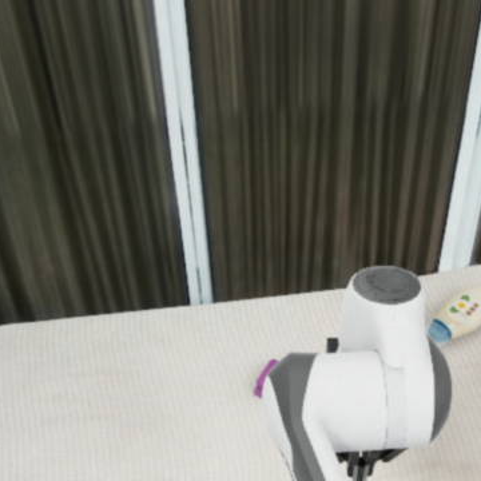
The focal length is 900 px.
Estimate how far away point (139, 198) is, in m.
1.801
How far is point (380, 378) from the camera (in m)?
0.852
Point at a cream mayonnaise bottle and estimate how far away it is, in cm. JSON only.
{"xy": [453, 315], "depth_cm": 164.3}
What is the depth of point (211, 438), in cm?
150.4
